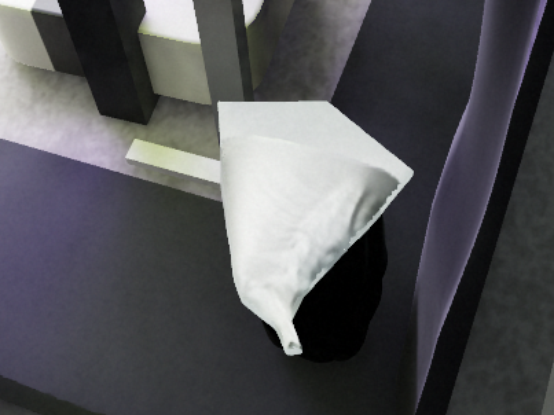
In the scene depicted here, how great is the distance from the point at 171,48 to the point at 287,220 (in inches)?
33.49

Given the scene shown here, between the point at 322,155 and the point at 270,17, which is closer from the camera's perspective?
the point at 322,155

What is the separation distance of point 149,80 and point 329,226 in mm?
1004

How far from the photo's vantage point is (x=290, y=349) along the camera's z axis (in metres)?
1.46

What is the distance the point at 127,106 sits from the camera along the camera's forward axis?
2.42m

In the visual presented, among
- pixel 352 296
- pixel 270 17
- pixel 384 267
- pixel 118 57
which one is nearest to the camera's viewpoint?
pixel 352 296

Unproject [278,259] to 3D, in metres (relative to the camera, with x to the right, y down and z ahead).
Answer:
(0.002, 0.086, 1.542)

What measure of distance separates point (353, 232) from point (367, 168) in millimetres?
119

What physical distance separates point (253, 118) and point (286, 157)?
0.10 m

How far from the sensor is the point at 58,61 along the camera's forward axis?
2.47 meters

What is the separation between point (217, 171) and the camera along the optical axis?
235.7 centimetres

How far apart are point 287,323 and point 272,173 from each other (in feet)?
0.91

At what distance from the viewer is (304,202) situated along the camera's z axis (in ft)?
5.20

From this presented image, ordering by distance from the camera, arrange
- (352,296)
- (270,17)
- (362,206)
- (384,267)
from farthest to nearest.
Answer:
1. (270,17)
2. (384,267)
3. (352,296)
4. (362,206)

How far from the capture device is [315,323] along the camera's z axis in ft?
5.99

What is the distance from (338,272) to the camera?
1713 millimetres

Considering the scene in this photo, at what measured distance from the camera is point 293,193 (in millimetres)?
1599

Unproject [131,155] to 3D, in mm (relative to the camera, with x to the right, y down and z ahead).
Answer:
(-379, -135, 2393)

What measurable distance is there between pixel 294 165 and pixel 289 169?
1.2 centimetres

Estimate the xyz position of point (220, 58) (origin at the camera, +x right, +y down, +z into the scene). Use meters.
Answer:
(-0.114, -0.302, 1.882)

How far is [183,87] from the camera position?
239.7cm

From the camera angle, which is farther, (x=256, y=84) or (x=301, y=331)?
(x=256, y=84)

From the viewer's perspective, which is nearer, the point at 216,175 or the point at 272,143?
the point at 272,143
